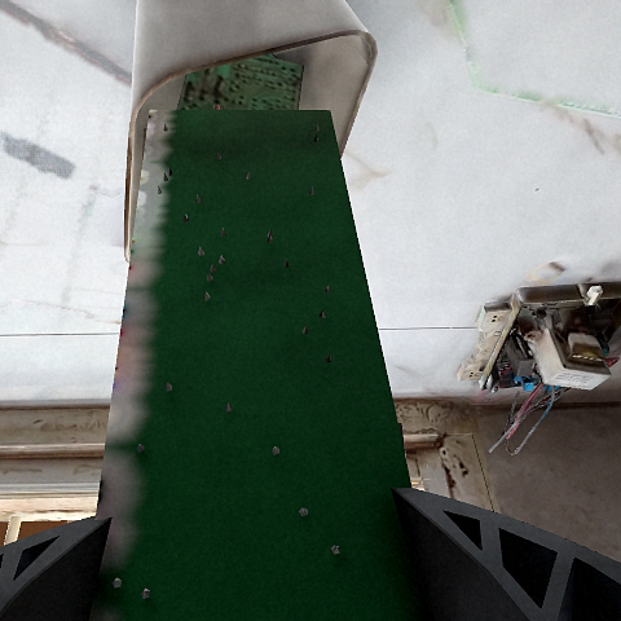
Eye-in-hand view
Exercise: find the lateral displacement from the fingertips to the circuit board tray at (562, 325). For the circuit board tray at (562, 325): 22.4cm to the right.
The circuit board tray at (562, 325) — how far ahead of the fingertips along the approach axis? Something like 27.8cm.
